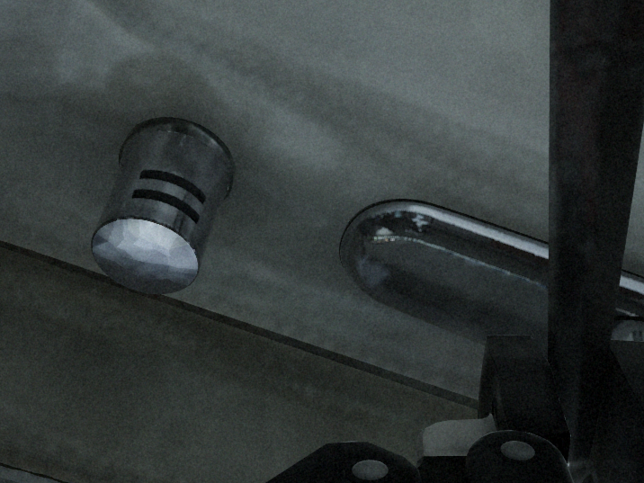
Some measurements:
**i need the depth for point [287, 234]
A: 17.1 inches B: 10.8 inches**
A

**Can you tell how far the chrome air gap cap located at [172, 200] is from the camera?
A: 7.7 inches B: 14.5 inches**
B

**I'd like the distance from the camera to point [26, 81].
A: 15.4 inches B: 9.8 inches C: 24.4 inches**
A

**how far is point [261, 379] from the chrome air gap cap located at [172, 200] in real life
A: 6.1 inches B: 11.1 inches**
A

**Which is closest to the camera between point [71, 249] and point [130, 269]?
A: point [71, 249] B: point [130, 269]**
B

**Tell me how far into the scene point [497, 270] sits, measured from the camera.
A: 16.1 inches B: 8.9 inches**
A

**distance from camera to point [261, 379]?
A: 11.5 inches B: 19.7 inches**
B

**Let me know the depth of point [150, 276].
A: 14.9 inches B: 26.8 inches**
A

